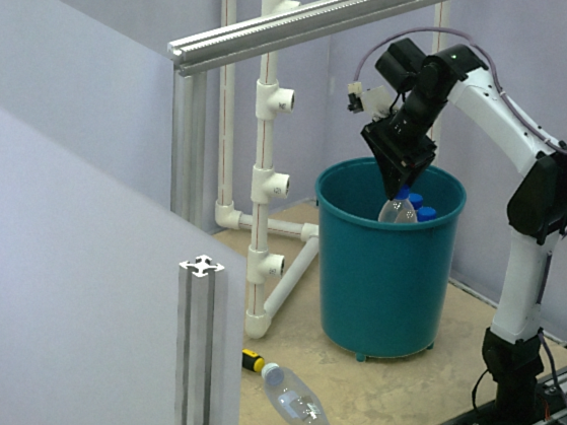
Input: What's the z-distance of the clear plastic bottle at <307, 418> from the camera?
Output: roughly 3.20 metres
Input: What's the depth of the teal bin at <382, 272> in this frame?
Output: roughly 3.33 metres
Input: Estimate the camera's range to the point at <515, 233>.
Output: roughly 3.13 metres
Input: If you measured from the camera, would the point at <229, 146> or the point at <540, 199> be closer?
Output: the point at <540, 199>
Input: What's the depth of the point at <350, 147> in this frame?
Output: roughly 3.90 metres
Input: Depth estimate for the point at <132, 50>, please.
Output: roughly 2.21 metres
